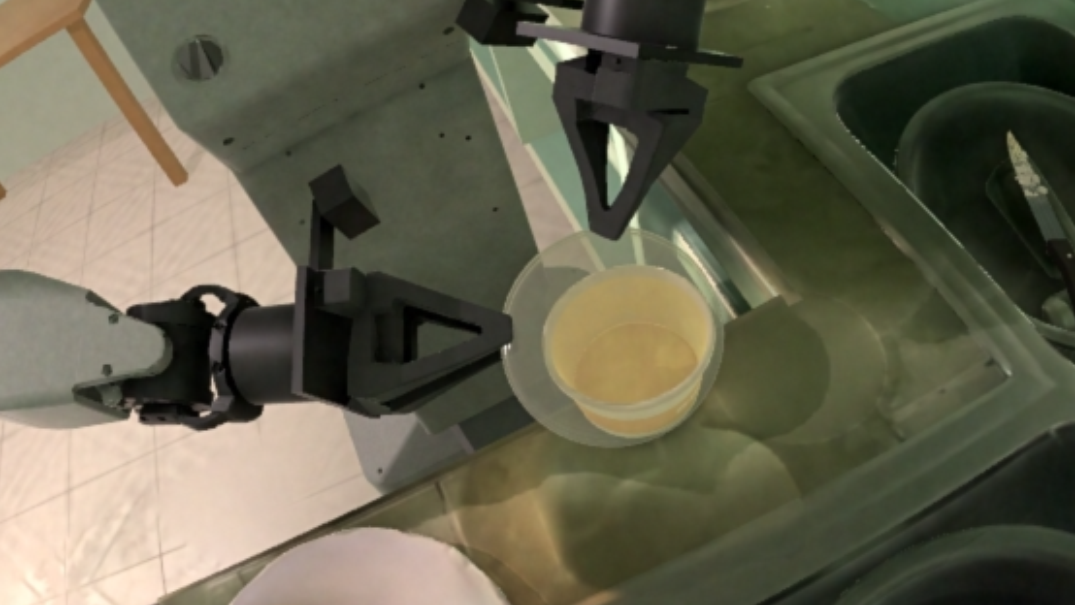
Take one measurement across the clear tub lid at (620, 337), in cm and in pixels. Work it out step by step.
Real size: about 10.7 cm
Edges: (514, 337), (723, 337)
Apparent size = 723 - 514 = 209 px
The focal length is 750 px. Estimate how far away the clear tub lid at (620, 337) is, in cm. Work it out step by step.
Depth = focal length * real size / apparent size = 750 * 10.7 / 209 = 38.4 cm
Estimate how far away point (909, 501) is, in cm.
39.0
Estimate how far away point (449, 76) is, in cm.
49.3
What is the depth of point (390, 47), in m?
0.414
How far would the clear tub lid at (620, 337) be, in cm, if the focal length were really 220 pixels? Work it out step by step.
Depth = focal length * real size / apparent size = 220 * 10.7 / 209 = 11.3 cm
